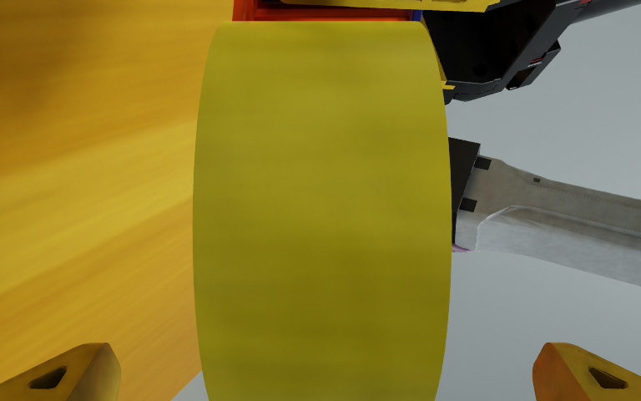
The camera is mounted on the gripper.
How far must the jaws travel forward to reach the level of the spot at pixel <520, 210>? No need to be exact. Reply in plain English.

The spot at pixel <520, 210>: 21 centimetres.

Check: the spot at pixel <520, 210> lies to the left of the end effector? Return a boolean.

false

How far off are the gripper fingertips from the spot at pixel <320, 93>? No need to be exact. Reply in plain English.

The gap is 6 centimetres.

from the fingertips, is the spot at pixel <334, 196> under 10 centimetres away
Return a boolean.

true

